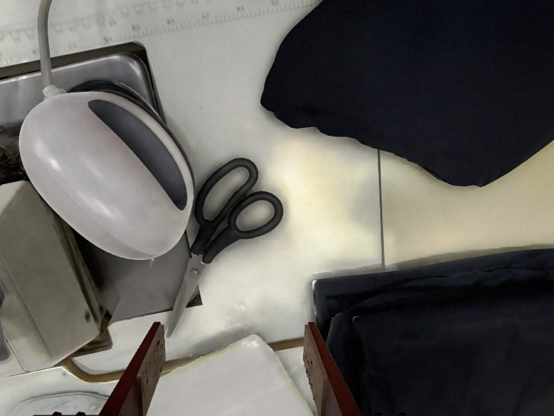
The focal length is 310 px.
Operator: which is deeper the light grey cord at x=42, y=19 or the black handled scissors at x=187, y=288
Use a full sentence.
Robot: From the camera's viewpoint, the farther of the light grey cord at x=42, y=19 and the black handled scissors at x=187, y=288 is the black handled scissors.
Operator: How far back from the lens is pixel x=158, y=120? A rough figure will do. Use a full sentence.
Robot: The estimated depth of pixel x=158, y=120 from the camera is 0.20 meters.
Operator: Give the range difference of pixel x=339, y=308 relative to pixel x=89, y=133. A rough figure will do. Use a full sentence.
Robot: The depth of pixel x=339, y=308 minus the depth of pixel x=89, y=133 comes out to 0.17 meters.
Operator: Please tell me the depth of pixel x=114, y=223 as seen from the camera. A rough figure will do. Use a full sentence.
Robot: By my estimate, pixel x=114, y=223 is 0.14 meters from the camera.
Operator: What's the distance from my viewpoint to pixel x=63, y=229? A rough figure will do. Use a full sentence.
Robot: By my estimate, pixel x=63, y=229 is 0.20 meters from the camera.
